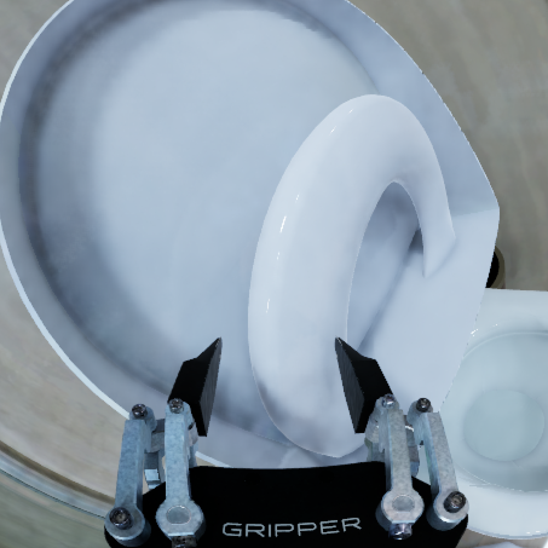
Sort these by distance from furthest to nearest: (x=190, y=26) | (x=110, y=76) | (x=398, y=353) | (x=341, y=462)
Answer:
(x=398, y=353), (x=341, y=462), (x=190, y=26), (x=110, y=76)

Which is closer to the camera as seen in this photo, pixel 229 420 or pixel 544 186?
pixel 229 420

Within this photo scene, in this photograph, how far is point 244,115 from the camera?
0.685 ft

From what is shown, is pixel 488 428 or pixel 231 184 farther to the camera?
pixel 488 428

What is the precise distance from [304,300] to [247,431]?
0.548 feet

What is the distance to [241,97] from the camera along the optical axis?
0.205 metres

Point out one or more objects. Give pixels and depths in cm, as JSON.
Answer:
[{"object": "toilet seat", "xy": [327, 192], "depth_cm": 15.1}]

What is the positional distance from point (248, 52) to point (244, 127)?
76 millimetres

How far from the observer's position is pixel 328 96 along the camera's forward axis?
0.255 m

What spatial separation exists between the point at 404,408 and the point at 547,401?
42.9 centimetres

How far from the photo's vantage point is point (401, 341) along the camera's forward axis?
32.2 cm

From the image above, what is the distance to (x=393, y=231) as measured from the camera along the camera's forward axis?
0.374m

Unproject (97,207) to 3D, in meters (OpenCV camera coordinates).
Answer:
(-0.108, -0.041, 0.153)

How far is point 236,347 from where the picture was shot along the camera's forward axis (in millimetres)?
231

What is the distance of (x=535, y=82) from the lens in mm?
289

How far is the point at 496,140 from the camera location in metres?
0.445

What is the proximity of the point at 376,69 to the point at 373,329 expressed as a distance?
0.332 meters

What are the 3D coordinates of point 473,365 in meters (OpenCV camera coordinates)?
(0.393, 0.182, 0.459)
